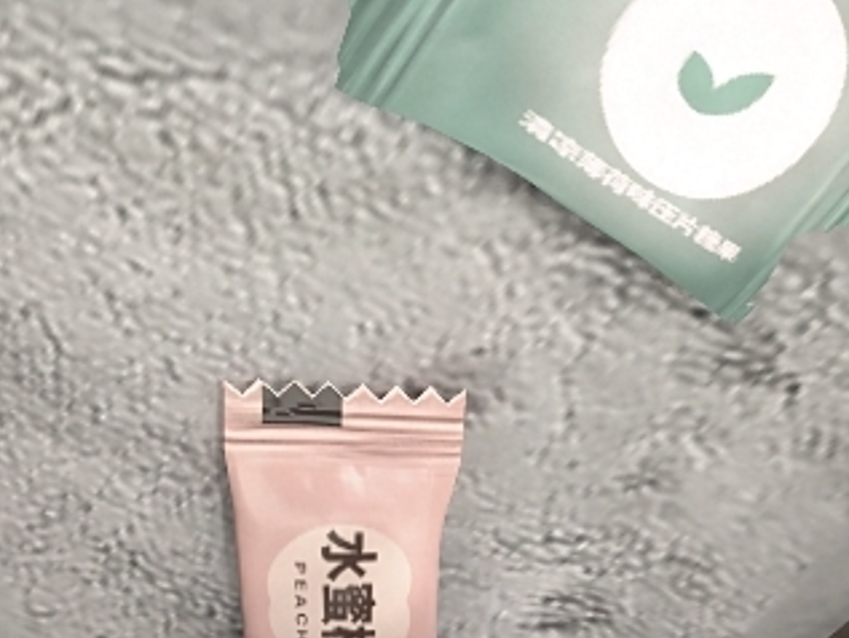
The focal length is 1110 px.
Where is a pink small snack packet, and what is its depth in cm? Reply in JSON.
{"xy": [344, 599], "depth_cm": 11.3}
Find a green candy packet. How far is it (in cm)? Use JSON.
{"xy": [625, 76], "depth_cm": 8.1}
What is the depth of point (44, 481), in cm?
11.1
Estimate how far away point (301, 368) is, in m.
0.103
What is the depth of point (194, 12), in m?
0.082
